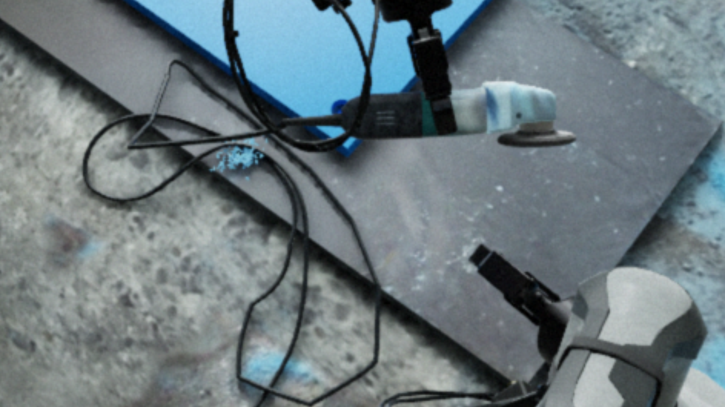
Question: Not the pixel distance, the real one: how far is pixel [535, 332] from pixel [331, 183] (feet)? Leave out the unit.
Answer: 1.1

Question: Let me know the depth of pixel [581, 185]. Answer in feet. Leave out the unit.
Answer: 4.4

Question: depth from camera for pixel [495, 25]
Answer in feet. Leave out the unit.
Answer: 4.8

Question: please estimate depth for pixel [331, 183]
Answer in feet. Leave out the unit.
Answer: 4.4

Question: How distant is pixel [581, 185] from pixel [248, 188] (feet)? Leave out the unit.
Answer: 1.4

